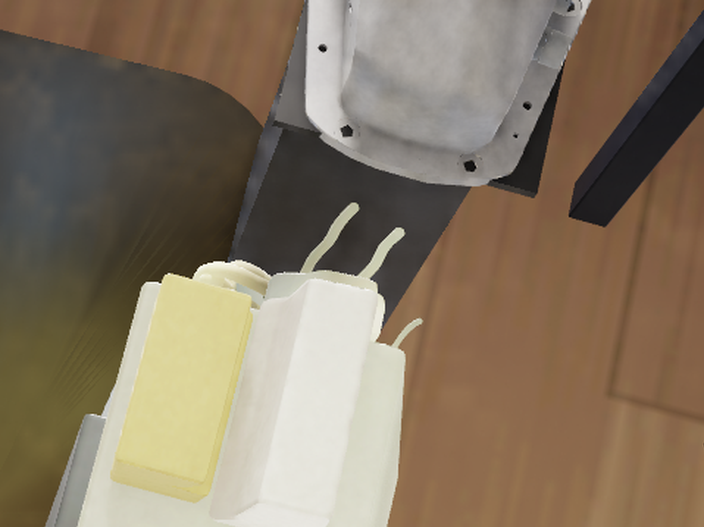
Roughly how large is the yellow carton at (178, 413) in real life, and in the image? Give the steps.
Physical size ≈ 10.6 cm
Endpoints: (157, 493), (212, 285)
Apparent size = √((212 − 157)² + (493 − 285)²) = 215 px
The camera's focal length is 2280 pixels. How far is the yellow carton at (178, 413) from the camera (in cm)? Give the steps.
Distance from the camera = focal length × physical size ÷ apparent size = 2280 × 10.6 ÷ 215 = 112.4 cm
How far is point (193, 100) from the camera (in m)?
1.978
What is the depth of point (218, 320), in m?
1.117
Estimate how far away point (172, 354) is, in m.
1.109
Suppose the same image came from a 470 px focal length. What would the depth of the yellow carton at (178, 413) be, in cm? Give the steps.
Distance from the camera = focal length × physical size ÷ apparent size = 470 × 10.6 ÷ 215 = 23.2 cm
